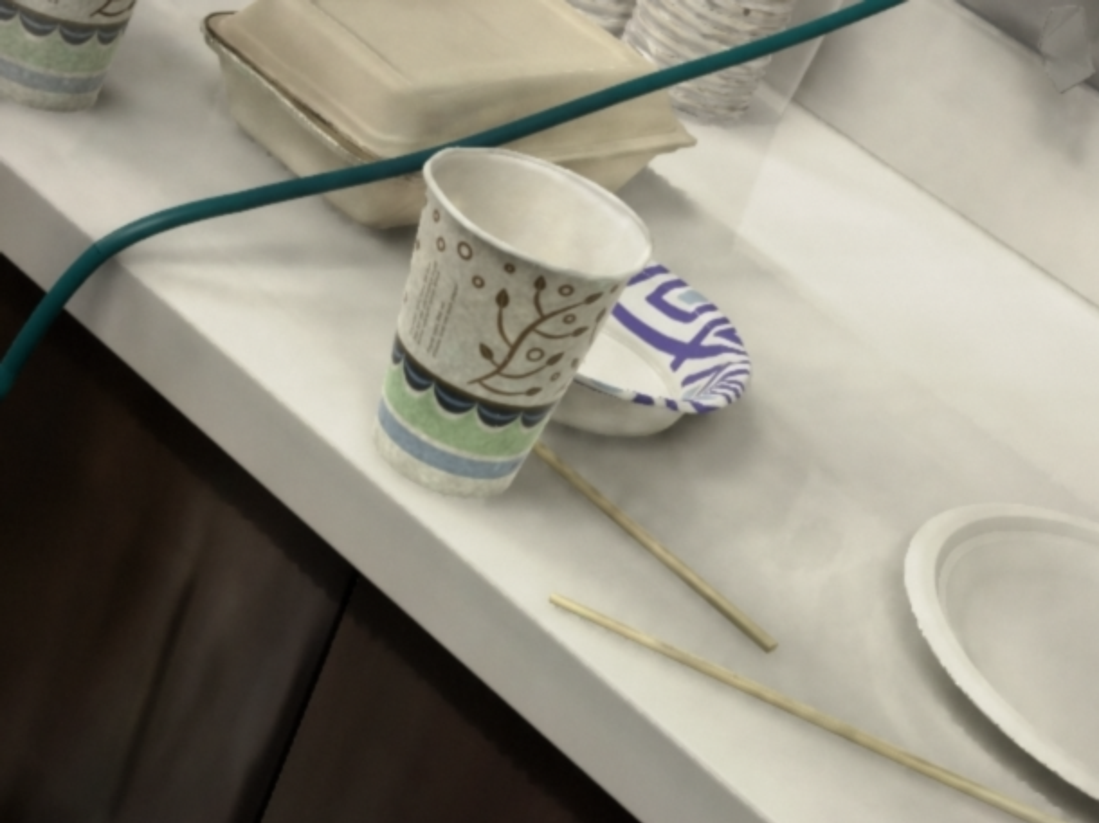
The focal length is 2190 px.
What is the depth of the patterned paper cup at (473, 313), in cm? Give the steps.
True span ≈ 13.4 cm
Edge pixels: (383, 458), (563, 169)
Apparent span = √((563 − 383)² + (458 − 169)²) = 340 px
Distance from the camera = focal length × true span / apparent span = 2190 × 13.4 / 340 = 86.3 cm
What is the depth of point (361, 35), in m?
1.019
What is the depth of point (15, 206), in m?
0.939
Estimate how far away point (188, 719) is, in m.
0.966
